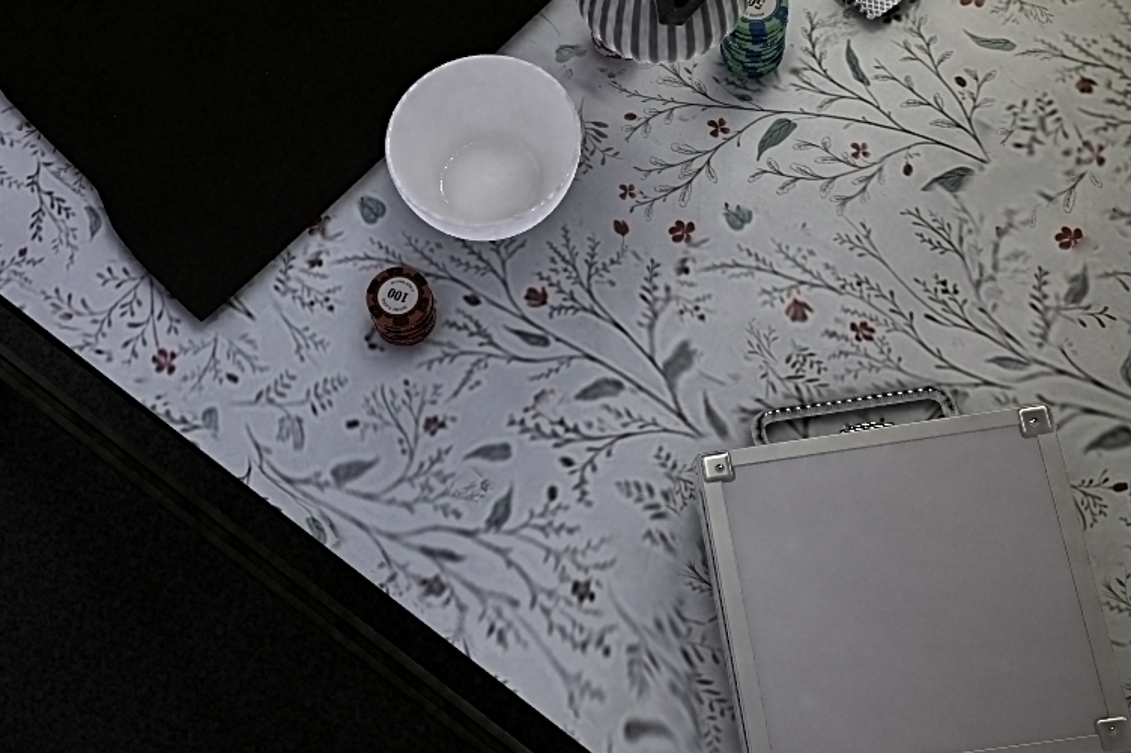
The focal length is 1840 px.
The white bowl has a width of twelve centimetres.
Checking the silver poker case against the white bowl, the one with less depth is the silver poker case.
